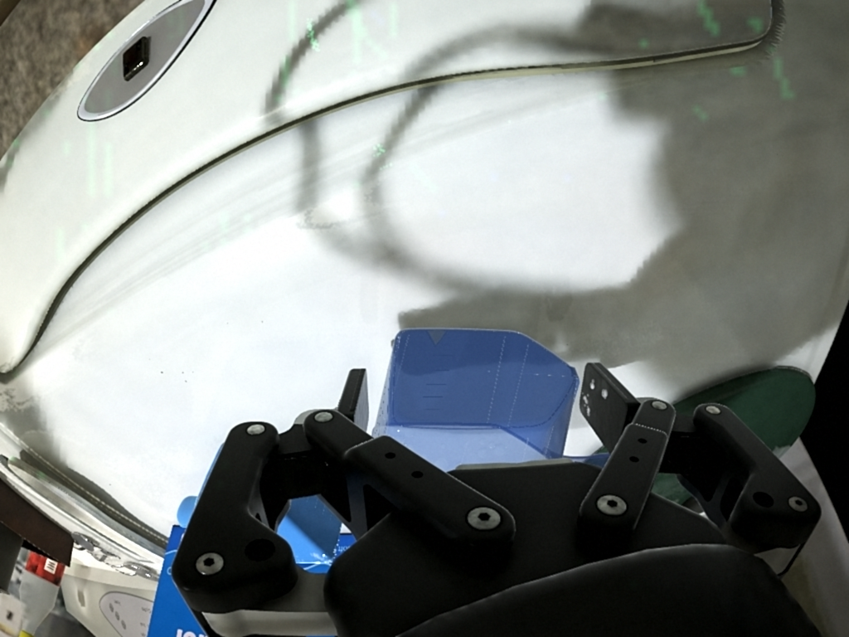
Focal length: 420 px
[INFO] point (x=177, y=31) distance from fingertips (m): 0.197
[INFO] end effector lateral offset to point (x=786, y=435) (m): right 0.259
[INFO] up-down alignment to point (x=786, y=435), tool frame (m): down 0.082
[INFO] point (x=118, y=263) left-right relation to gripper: left
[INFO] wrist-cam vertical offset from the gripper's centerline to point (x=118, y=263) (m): up 0.049
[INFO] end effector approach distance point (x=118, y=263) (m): 0.016
